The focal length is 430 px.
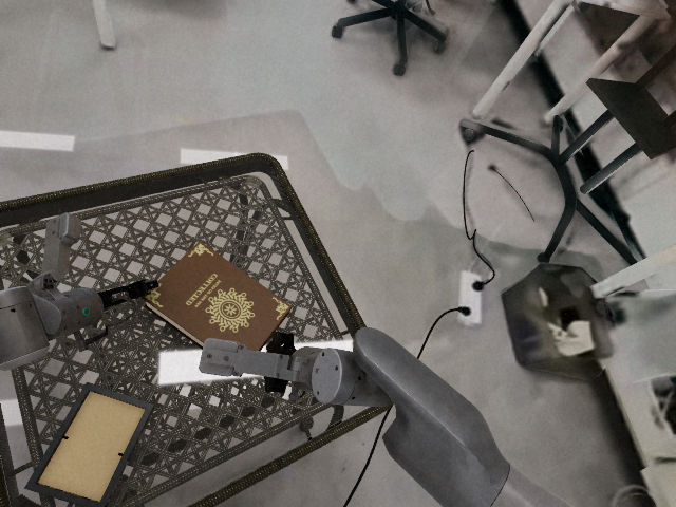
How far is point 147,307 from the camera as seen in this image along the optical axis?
0.77m

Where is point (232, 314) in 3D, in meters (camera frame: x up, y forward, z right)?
(-0.109, 0.763, -0.188)

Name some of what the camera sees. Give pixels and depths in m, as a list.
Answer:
- black bin (570, 339): 1.571 m
- desk (604, 4): 1.698 m
- white power strip (473, 315): 1.701 m

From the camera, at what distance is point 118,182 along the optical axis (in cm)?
87.3

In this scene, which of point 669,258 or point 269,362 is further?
point 669,258

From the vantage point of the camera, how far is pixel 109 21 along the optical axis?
177.2 cm

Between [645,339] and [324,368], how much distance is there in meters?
1.75

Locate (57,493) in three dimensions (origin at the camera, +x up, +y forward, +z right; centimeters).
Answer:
(-34.1, 60.6, -39.8)

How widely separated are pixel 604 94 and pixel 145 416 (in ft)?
6.13

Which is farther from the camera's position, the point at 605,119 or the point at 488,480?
the point at 605,119

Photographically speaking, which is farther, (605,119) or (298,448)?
(605,119)

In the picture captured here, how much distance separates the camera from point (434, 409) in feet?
1.32

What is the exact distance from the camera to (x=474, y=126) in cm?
218.3

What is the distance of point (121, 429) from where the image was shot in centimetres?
66.9

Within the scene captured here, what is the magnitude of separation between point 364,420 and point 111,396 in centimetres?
43.1

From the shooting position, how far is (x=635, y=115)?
1.64m

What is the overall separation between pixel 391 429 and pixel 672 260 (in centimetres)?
145.8

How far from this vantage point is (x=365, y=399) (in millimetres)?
457
